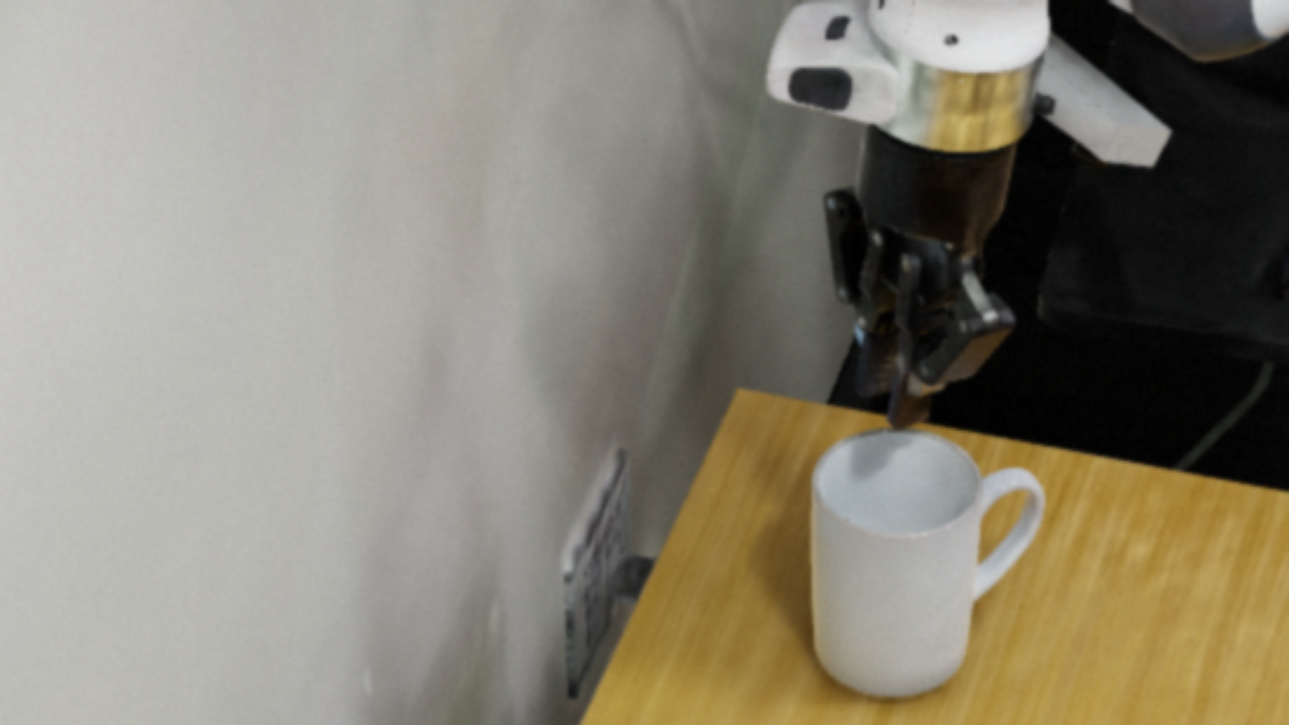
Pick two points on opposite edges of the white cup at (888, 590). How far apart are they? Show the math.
Actual span ~ 14.2 cm
Edges: (850, 687), (949, 440)
Apparent span = sqrt((949 - 850)**2 + (687 - 440)**2) = 266 px
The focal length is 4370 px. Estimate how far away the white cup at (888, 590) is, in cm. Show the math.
Depth = focal length * actual span / apparent span = 4370 * 14.2 / 266 = 233.3 cm
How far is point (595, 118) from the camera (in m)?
2.73
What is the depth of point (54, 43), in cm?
184.3
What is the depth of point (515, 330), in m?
2.64
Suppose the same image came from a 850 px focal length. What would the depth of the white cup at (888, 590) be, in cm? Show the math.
Depth = focal length * actual span / apparent span = 850 * 14.2 / 266 = 45.4 cm
